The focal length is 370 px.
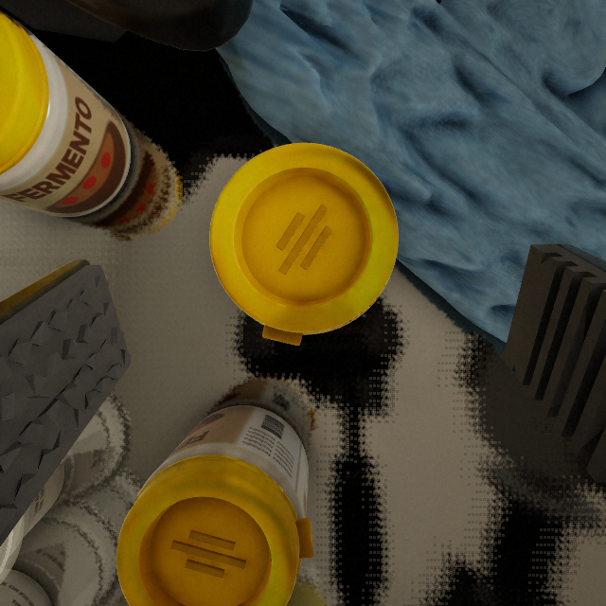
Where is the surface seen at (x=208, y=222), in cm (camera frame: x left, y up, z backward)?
(4.2, 3.6, -16.6)

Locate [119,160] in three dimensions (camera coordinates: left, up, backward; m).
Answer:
(0.076, 0.059, -0.156)

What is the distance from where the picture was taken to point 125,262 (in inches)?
6.63

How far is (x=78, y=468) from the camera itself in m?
0.17

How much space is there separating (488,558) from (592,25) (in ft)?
0.71

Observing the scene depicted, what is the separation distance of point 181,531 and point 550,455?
0.15 m

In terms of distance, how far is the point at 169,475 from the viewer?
0.359 ft

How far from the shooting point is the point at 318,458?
167mm

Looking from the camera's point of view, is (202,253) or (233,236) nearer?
(233,236)

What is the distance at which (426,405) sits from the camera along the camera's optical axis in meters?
0.17

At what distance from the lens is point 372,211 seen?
4.04 inches

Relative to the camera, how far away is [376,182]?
0.10 meters

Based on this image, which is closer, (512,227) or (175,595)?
(175,595)

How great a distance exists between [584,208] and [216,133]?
0.15 metres

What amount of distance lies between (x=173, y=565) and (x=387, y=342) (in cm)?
11.1

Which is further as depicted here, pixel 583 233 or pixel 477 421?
pixel 477 421

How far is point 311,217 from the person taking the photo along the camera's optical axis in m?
0.11
